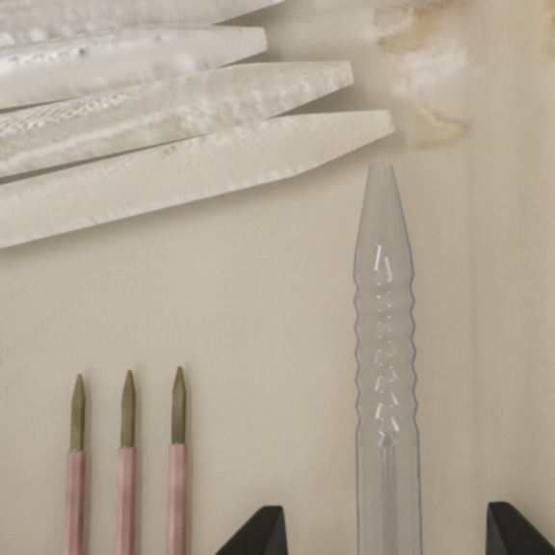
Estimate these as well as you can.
Operator: Determine which is closer to the fingertips between the pink stick at [127, 424] and the clear tube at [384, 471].
Robot: The clear tube
Operator: How far away from the viewer does pixel [362, 198] sit?
Robot: 13.3 centimeters
Operator: Robot, how far up or down in your own frame do you need to shift to line up with pixel [362, 198]?
Robot: Up: 3.7 centimeters
Operator: How far are the fingers' ends from pixel [239, 480]?
Robot: 2.7 centimeters
